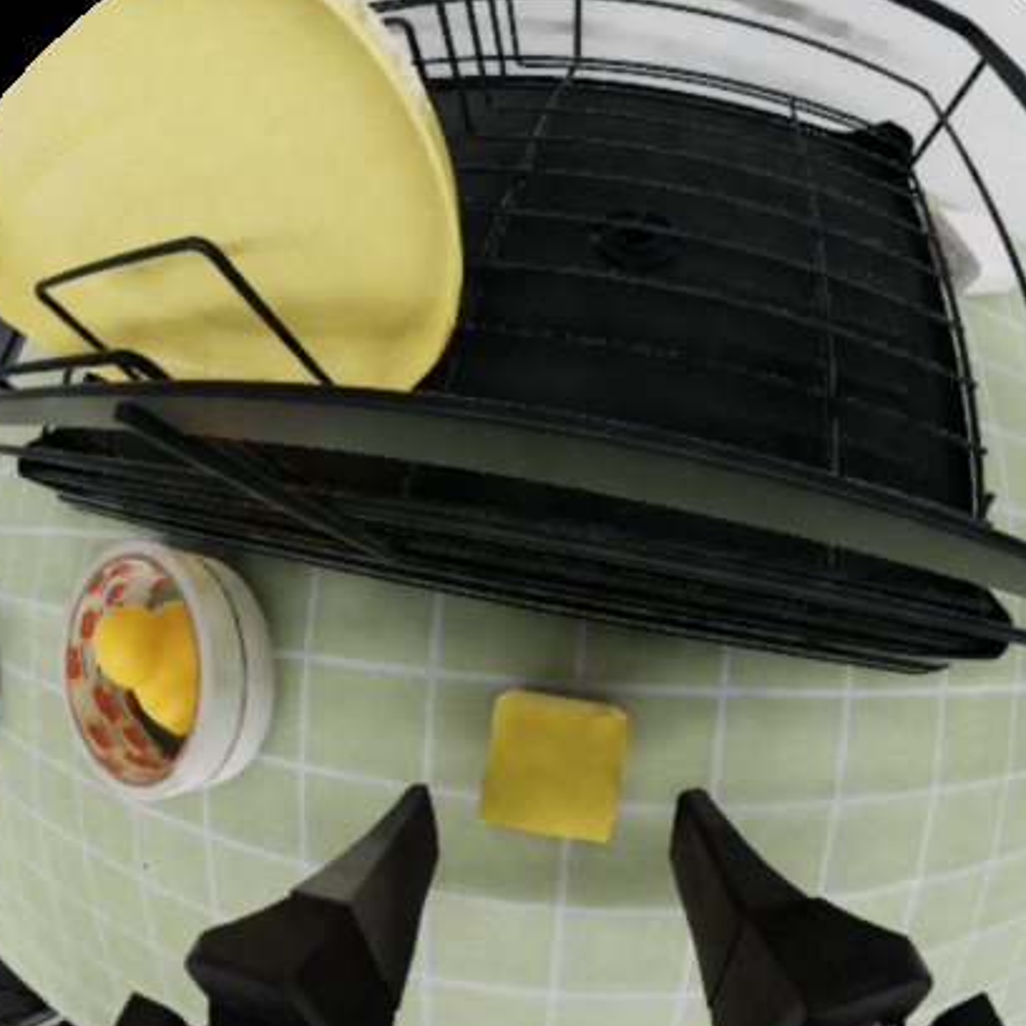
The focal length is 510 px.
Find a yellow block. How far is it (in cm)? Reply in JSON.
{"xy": [554, 785], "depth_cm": 12.2}
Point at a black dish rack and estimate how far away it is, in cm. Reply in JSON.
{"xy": [599, 456], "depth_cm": 3.9}
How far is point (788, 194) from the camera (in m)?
0.180
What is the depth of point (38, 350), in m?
0.195
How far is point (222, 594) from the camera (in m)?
0.145
